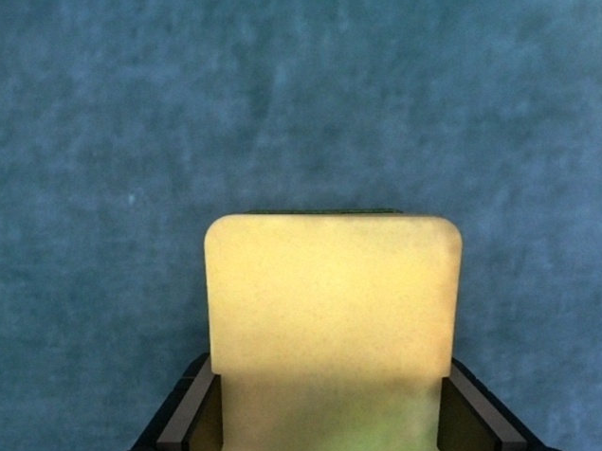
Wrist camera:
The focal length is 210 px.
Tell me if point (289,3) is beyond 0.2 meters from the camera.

no

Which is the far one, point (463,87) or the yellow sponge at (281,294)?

point (463,87)

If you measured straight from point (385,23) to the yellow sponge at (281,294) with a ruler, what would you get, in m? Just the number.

0.104

